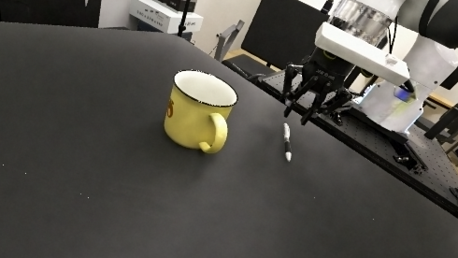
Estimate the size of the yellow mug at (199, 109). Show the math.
Real size ~ 12.1 cm
Edges: (189, 147), (209, 74)
Size in the image = sqrt((209 - 189)**2 + (147 - 74)**2) = 76 px
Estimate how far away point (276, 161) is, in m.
0.385
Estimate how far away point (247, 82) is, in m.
0.634
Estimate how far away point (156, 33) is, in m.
0.670
